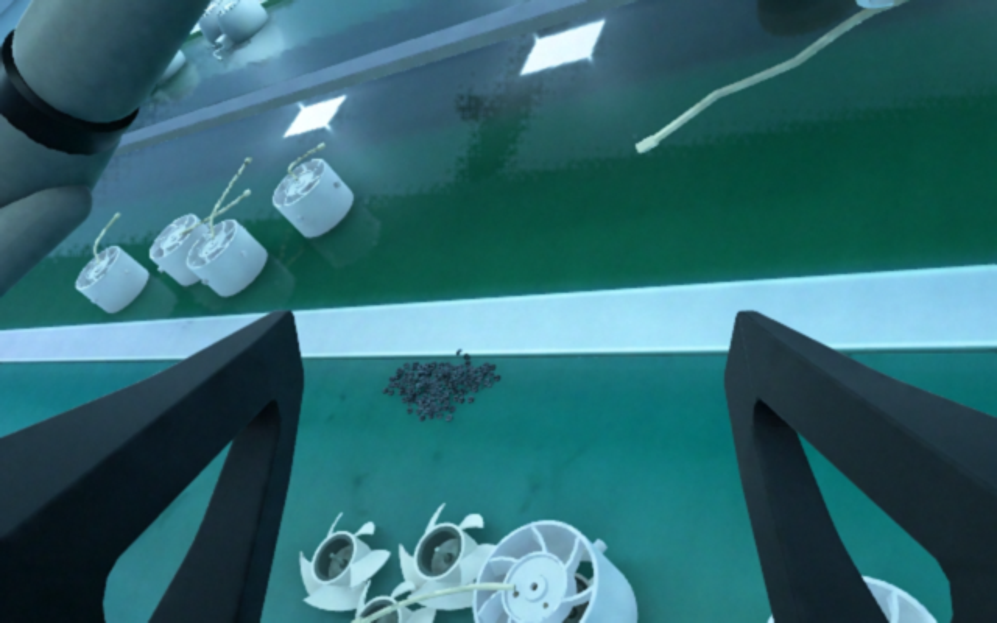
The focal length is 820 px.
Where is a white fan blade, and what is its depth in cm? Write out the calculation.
Position in the image: (332, 559)
Edge pixels: (312, 605), (364, 523)
Apparent span = sqrt((364 - 312)^2 + (605 - 523)^2) = 97 px
Actual span ≈ 4.5 cm
Distance from the camera = focal length * actual span / apparent span = 820 * 4.5 / 97 = 38.0 cm
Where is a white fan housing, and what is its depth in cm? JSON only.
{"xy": [522, 572], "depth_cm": 29.3}
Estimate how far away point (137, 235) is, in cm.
80.8
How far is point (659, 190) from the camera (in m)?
0.446
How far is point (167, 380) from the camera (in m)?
0.090
